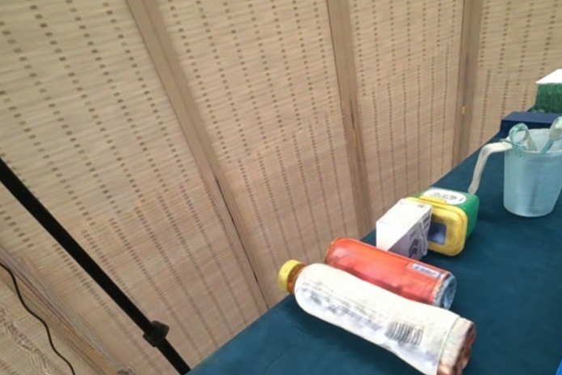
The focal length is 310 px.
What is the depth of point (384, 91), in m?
1.061
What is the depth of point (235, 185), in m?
0.947
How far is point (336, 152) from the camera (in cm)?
107.4
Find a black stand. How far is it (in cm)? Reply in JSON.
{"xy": [18, 189], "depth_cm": 39.7}
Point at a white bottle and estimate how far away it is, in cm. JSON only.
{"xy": [373, 316], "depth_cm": 30.1}
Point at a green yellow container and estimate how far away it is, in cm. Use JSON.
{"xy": [455, 224], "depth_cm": 38.4}
